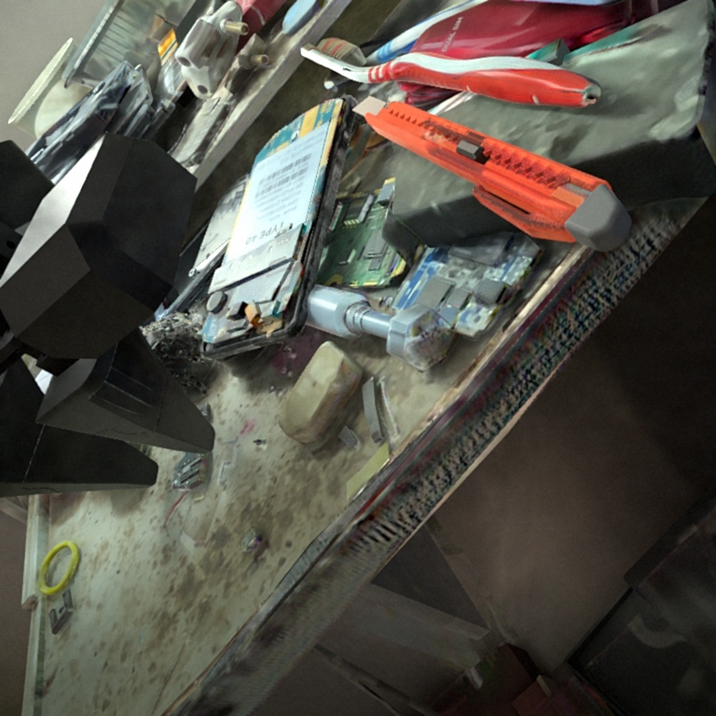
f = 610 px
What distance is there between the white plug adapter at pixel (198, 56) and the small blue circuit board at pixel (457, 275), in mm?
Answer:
~207mm
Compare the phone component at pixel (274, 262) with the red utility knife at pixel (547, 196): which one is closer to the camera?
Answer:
the red utility knife
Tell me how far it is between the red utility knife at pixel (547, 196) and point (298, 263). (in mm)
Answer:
~113mm
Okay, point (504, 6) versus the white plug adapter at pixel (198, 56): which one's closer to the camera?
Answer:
point (504, 6)
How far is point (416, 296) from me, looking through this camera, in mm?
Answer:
~207mm
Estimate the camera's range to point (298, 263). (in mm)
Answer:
~234mm
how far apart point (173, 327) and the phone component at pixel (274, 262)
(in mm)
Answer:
~75mm
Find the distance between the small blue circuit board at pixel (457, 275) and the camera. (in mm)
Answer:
~198mm
